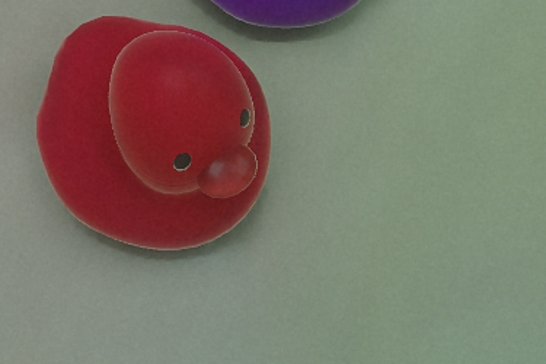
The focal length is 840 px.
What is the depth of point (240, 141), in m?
0.154
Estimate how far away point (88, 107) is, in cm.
16.9
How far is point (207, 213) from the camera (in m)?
0.166
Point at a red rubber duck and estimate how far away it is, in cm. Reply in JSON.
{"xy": [118, 114], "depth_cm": 14.8}
